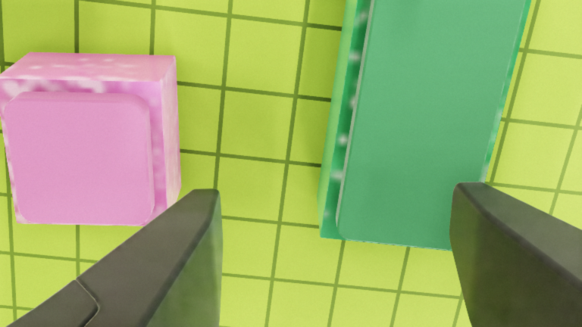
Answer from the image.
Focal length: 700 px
the magenta toy brick at (x=59, y=113) lateral side relative to the gripper = left
end effector advance needed to reach the surface at (x=244, y=105) (metres) = 0.051
the surface at (x=155, y=160) L/R of the gripper = left
gripper approach distance the magenta toy brick at (x=59, y=113) (metres) = 0.028
fingertips → the surface at (x=148, y=206) (metres) = 0.046
the surface at (x=155, y=160) depth value (metres) = 0.140
the surface at (x=244, y=105) side relative to gripper (left/right) = left
